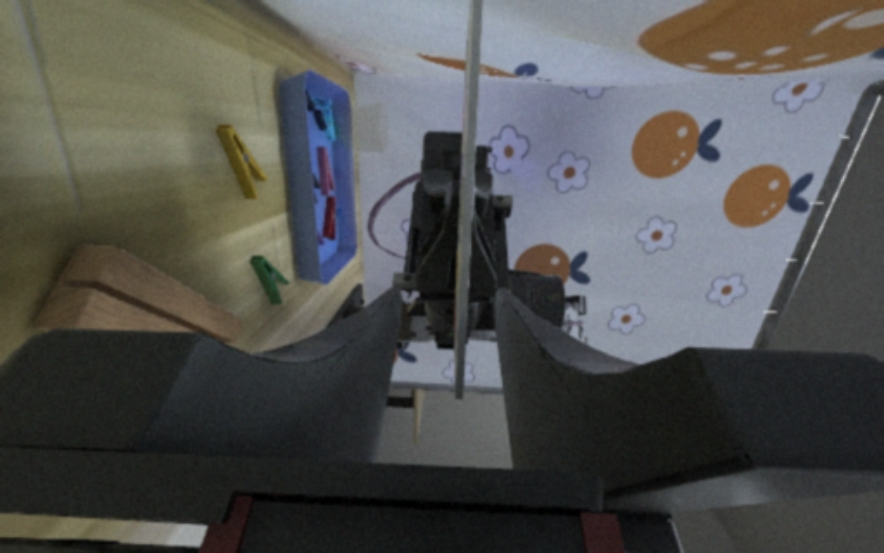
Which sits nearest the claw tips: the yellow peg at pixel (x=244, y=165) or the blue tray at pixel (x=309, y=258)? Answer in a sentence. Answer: Pretty sure it's the yellow peg.
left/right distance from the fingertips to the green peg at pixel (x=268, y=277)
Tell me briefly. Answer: Maybe 20 cm to the left.
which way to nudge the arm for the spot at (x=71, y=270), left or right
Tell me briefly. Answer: Left, judging by the image.
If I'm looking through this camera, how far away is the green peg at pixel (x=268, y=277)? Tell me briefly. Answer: Depth: 39 cm.
